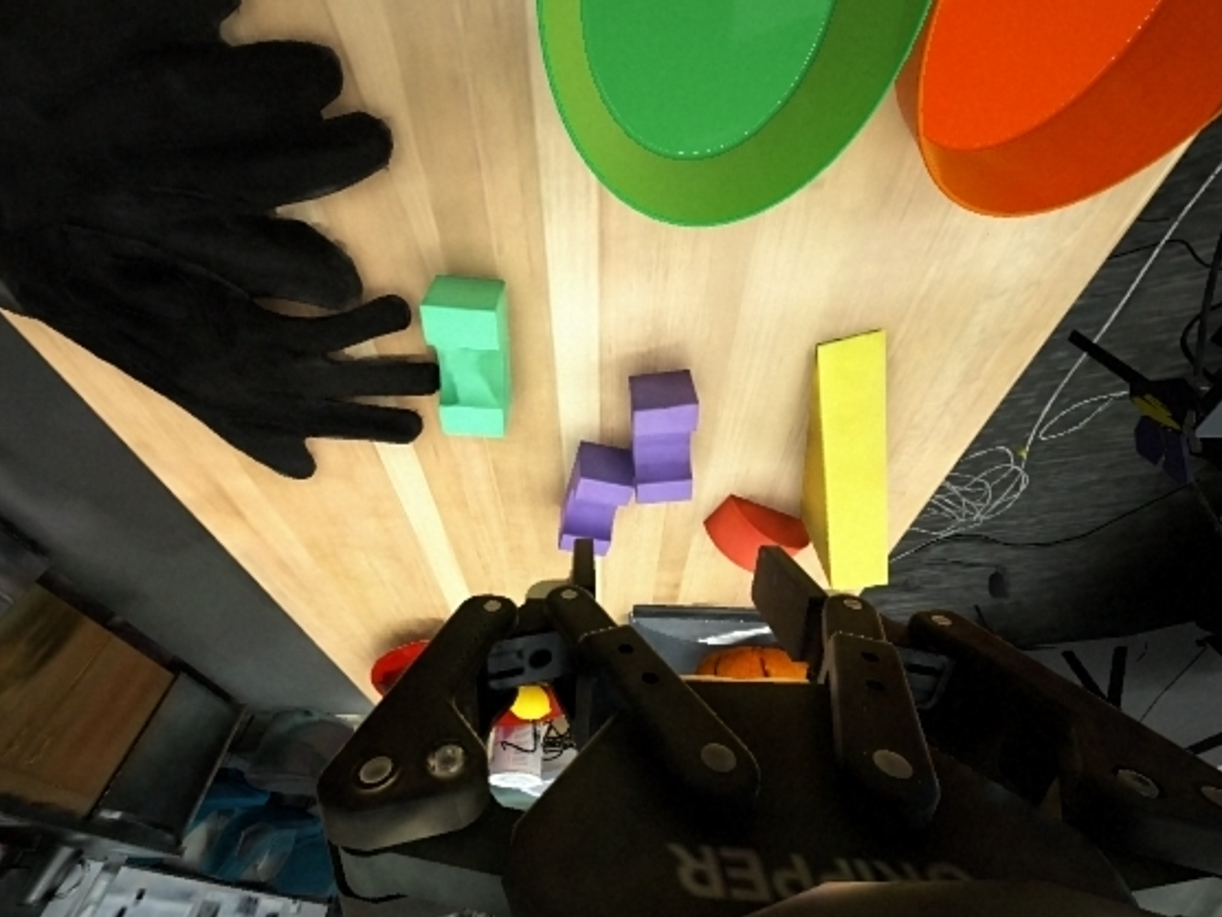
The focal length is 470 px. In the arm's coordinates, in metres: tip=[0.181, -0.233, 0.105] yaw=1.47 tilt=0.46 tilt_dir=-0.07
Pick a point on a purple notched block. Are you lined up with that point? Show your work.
Purple notched block: at (603, 465)
Where the gripper would land: (638, 344)
Error right in the image ≈ -0.017 m
Error up in the image ≈ -0.073 m
Image right, in the arm's axes = (cos(yaw), sin(yaw)) = (cos(1.47), sin(1.47)) = (0.101, 0.995)
Image up, in the arm's axes = (-sin(yaw), cos(yaw)) = (-0.995, 0.101)
Move = error right × image right + error up × image up = -0.017 × (0.101, 0.995) + (-0.073) × (-0.995, 0.101) = (0.071, -0.024) m
Goal = tip + move = (0.181, -0.233) + (0.071, -0.024) = (0.252, -0.257) m
Length of the move = √(0.071² + (-0.024)²) = 0.075 m
Lined up (within 0.02 m)? 0.075 ≥ 0.02, so no
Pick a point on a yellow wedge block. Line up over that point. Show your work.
Yellow wedge block: at (838, 495)
Where the gripper would land: (638, 344)
Error right in the image ≈ 0.135 m
Error up in the image ≈ -0.076 m
Image right, in the arm's axes = (cos(yaw), sin(yaw)) = (cos(1.47), sin(1.47)) = (0.101, 0.995)
Image up, in the arm's axes = (-sin(yaw), cos(yaw)) = (-0.995, 0.101)
Move = error right × image right + error up × image up = 0.135 × (0.101, 0.995) + (-0.076) × (-0.995, 0.101) = (0.089, 0.127) m
Goal = tip + move = (0.181, -0.233) + (0.089, 0.127) = (0.270, -0.106) m
Length of the move = √(0.089² + 0.127²) = 0.155 m
Lined up before moving (within 0.02 m)? 0.155 ≥ 0.02, so no
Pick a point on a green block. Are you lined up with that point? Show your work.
Green block: at (447, 319)
Where the gripper would land: (638, 344)
Error right in the image ≈ -0.097 m
Error up in the image ≈ 0.028 m
Image right, in the arm's axes = (cos(yaw), sin(yaw)) = (cos(1.47), sin(1.47)) = (0.101, 0.995)
Image up, in the arm's axes = (-sin(yaw), cos(yaw)) = (-0.995, 0.101)
Move = error right × image right + error up × image up = -0.097 × (0.101, 0.995) + 0.028 × (-0.995, 0.101) = (-0.038, -0.094) m
Goal = tip + move = (0.181, -0.233) + (-0.038, -0.094) = (0.143, -0.327) m
Length of the move = √((-0.038)² + (-0.094)²) = 0.101 m
Lined up (within 0.02 m)? 0.101 ≥ 0.02, so no
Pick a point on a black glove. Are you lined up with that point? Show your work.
Black glove: at (91, 297)
Where the gripper would land: (638, 344)
Error right in the image ≈ -0.280 m
Error up in the image ≈ 0.027 m
Image right, in the arm's axes = (cos(yaw), sin(yaw)) = (cos(1.47), sin(1.47)) = (0.101, 0.995)
Image up, in the arm's axes = (-sin(yaw), cos(yaw)) = (-0.995, 0.101)
Move = error right × image right + error up × image up = -0.280 × (0.101, 0.995) + 0.027 × (-0.995, 0.101) = (-0.055, -0.276) m
Goal = tip + move = (0.181, -0.233) + (-0.055, -0.276) = (0.126, -0.509) m
Length of the move = √((-0.055)² + (-0.276)²) = 0.281 m
Lined up (within 0.02 m)? 0.281 ≥ 0.02, so no
